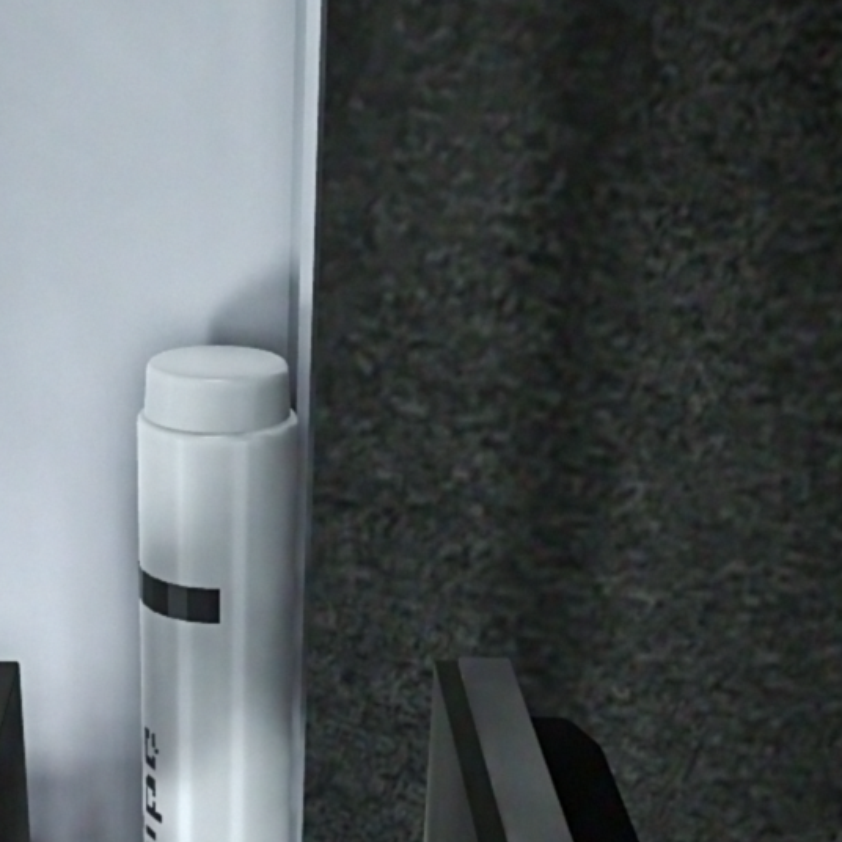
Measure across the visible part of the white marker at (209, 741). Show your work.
Actual size ≈ 1.5 cm
Endpoints: (143, 741), (290, 741)
Apparent size = 290 - 143 = 147 px
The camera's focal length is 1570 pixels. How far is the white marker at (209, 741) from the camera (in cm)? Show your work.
Distance = focal length * actual size / apparent size = 1570 * 1.5 / 147 = 16.0 cm
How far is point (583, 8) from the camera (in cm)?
75.1
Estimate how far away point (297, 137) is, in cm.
14.4
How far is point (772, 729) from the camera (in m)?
0.86
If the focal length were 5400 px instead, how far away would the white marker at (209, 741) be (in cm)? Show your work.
Distance = focal length * actual size / apparent size = 5400 * 1.5 / 147 = 55.1 cm
